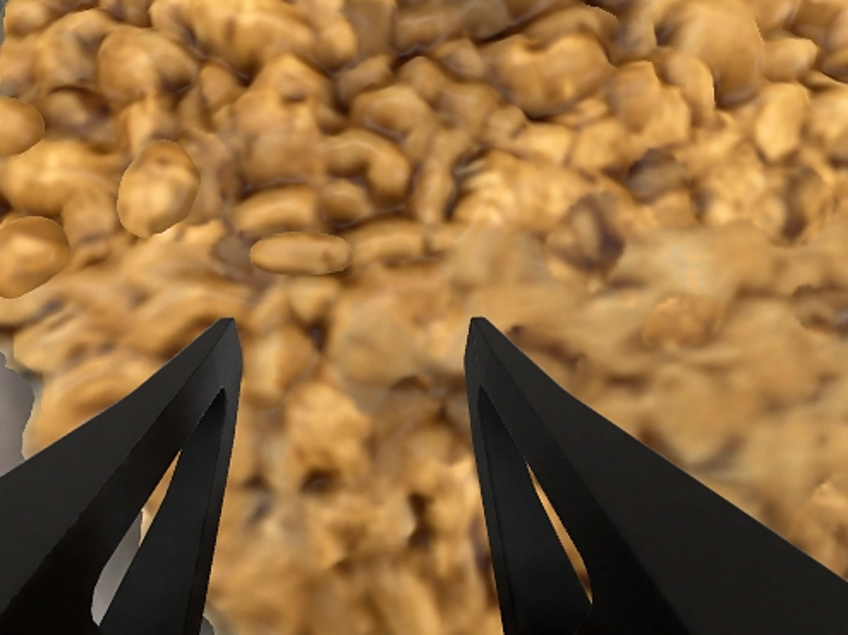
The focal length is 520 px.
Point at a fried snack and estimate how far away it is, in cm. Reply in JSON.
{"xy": [321, 246], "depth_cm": 17.5}
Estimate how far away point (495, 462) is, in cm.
9.8
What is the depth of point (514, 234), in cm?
18.8
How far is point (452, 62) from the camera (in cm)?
19.4
